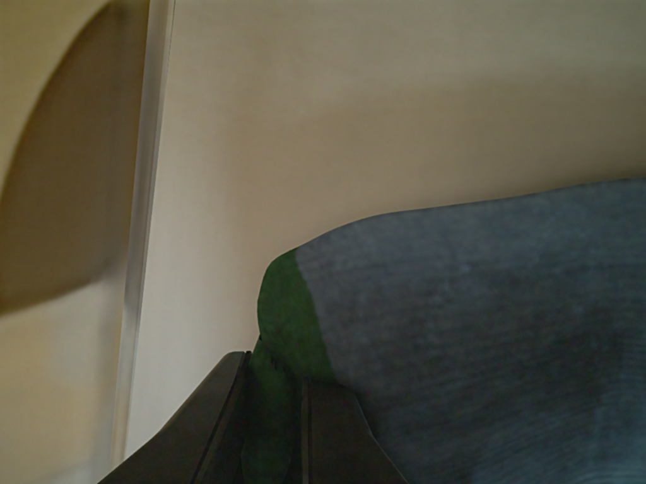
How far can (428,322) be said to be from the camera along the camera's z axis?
103mm

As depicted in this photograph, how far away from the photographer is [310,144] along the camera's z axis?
0.161 meters

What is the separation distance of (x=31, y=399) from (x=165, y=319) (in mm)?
82

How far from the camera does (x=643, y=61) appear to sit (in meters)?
0.113

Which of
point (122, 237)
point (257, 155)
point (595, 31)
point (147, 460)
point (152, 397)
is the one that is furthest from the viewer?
point (122, 237)

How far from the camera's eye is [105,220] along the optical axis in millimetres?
251

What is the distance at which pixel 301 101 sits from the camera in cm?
16.0

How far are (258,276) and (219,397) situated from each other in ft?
0.251

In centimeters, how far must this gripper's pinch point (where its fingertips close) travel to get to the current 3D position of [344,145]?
5.3

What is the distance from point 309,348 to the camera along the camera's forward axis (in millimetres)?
108

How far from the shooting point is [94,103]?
0.229m

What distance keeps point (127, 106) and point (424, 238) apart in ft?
0.531

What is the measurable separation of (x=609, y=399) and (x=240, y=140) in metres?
0.101

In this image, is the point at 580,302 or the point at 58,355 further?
the point at 58,355

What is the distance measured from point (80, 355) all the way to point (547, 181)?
0.195m

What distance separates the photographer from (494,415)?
0.111 metres

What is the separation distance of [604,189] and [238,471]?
0.069 meters

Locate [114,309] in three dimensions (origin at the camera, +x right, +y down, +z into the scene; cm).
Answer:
(-7.6, 2.4, 27.1)

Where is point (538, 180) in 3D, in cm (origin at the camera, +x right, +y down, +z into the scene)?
(3.7, -1.1, 12.8)

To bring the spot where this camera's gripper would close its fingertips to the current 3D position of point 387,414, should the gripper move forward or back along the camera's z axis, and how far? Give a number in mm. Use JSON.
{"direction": "back", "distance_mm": 21}

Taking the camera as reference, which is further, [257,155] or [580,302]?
[257,155]

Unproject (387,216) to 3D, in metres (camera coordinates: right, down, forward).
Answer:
(0.009, -0.004, 0.104)

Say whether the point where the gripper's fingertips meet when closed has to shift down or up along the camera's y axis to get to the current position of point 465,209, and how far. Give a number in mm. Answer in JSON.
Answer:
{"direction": "up", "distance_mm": 29}

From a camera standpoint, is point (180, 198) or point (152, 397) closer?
point (180, 198)

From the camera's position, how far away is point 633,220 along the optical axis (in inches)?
3.64

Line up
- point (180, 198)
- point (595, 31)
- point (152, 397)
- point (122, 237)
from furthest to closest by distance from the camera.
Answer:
1. point (122, 237)
2. point (152, 397)
3. point (180, 198)
4. point (595, 31)

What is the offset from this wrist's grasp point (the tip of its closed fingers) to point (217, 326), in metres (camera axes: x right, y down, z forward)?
(-0.020, -0.003, 0.066)
